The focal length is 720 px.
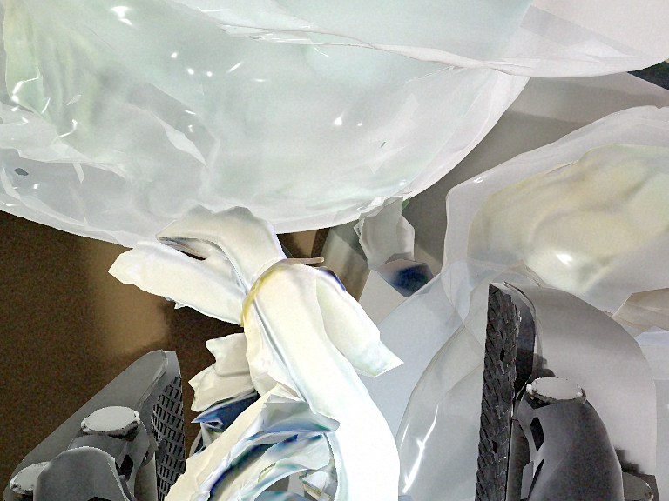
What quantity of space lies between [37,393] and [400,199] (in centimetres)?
20.7

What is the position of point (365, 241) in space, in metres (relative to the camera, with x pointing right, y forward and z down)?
(0.014, 0.329, -0.004)

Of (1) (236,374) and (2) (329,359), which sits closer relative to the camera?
(2) (329,359)

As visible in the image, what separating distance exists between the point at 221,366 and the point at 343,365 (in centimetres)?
6.2

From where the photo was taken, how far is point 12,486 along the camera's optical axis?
9.8 centimetres

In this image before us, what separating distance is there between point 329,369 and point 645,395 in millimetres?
187

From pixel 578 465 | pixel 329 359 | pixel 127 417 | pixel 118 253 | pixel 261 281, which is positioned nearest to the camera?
pixel 578 465

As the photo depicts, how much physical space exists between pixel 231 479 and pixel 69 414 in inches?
5.03

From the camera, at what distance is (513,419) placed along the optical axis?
103 millimetres

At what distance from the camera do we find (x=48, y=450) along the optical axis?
0.362 ft

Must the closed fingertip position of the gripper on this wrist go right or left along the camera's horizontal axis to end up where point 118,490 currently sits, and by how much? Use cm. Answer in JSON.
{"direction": "left", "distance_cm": 2.2}

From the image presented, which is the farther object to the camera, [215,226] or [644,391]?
[215,226]

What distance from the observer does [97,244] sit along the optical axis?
400mm

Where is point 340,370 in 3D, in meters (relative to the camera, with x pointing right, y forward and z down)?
(0.002, 0.281, 0.047)

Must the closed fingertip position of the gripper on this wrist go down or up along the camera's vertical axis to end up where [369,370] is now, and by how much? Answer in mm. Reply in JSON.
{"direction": "down", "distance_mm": 21}

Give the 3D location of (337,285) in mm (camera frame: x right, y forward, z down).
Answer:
(1, 304, 15)

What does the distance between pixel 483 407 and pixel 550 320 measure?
0.030 m

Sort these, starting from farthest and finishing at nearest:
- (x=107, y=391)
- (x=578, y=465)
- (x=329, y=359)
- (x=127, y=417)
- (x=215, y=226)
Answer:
(x=215, y=226) > (x=329, y=359) > (x=107, y=391) > (x=127, y=417) > (x=578, y=465)

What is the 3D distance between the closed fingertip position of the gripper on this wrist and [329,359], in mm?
128

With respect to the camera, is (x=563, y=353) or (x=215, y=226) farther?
(x=215, y=226)

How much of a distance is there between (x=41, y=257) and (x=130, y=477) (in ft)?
1.085

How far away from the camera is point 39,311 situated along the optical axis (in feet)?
1.250

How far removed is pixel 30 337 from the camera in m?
0.375

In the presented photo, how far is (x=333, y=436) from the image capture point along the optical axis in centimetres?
28.2

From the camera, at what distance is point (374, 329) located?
0.292m

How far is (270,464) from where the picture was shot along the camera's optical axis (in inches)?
10.55

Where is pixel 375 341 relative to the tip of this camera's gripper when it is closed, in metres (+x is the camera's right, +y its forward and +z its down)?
(0.017, 0.134, 0.010)
